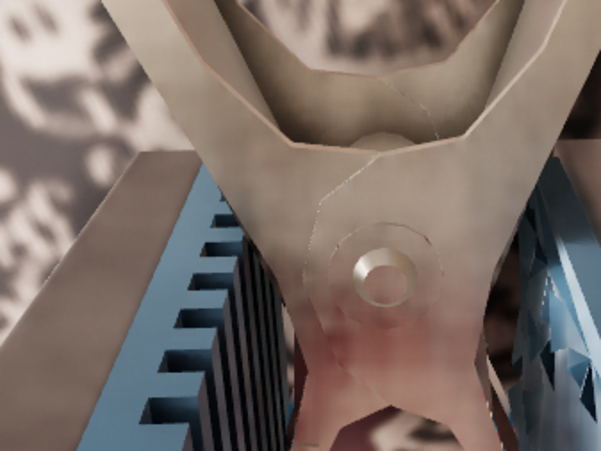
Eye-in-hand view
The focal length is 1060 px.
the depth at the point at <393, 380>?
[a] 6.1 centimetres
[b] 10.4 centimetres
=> a
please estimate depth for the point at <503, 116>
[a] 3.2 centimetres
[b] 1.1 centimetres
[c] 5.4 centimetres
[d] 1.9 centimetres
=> c
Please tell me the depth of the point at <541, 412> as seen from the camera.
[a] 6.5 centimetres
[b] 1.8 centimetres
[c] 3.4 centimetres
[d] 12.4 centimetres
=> a
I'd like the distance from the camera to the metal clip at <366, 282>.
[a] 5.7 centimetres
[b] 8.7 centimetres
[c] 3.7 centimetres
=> a
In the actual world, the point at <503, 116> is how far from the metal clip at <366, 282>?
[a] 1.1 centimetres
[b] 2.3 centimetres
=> a
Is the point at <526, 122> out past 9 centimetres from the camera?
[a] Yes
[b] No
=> b
